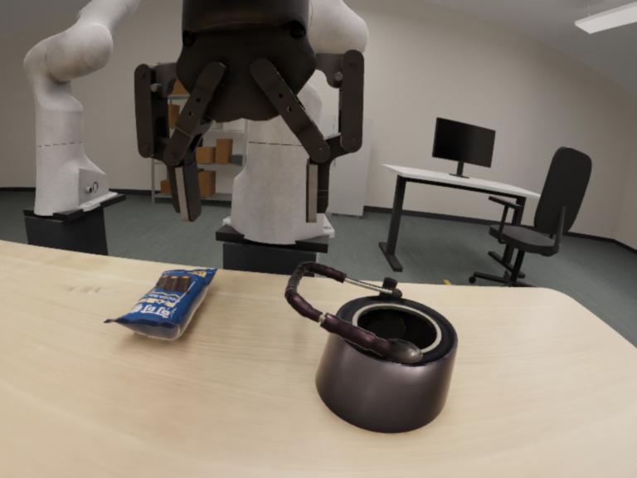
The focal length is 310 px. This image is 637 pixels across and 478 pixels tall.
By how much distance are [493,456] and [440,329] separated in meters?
0.09

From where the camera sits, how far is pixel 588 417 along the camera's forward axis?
151mm

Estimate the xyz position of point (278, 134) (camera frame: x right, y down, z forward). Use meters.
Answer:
(-0.055, -0.144, 0.413)

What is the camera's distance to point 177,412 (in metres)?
0.16

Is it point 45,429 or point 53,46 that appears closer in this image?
point 45,429

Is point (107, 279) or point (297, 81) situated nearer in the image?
point (297, 81)

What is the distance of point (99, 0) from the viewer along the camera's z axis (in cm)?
44.1

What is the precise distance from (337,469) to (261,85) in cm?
20.9

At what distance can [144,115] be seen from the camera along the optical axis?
0.16 meters

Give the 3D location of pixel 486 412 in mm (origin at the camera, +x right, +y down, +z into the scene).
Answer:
(118, 121, 175)

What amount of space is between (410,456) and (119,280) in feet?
1.07

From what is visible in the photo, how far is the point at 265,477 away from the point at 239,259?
1.163 feet

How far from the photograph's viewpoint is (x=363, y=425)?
163 mm

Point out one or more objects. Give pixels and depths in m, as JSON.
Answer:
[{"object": "black teapot", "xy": [387, 352], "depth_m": 0.154}, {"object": "blue snack packet", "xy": [147, 315], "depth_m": 0.204}]

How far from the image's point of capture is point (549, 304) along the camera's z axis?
33.6 centimetres

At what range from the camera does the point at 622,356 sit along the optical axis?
214 millimetres

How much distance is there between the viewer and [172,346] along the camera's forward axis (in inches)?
8.61

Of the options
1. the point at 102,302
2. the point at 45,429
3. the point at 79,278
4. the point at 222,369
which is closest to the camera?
the point at 45,429
